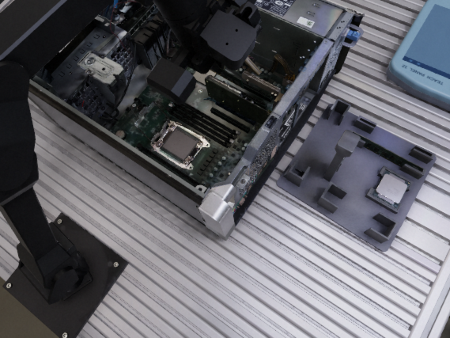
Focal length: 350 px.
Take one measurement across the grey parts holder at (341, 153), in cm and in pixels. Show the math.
Actual size ≈ 21.9 cm
Opposite edges: (305, 139), (411, 204)
Size in pixels = √((411 - 305)² + (204 - 139)²) = 124 px
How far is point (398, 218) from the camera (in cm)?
61.9
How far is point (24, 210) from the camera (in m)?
0.40
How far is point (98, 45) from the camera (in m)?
0.71
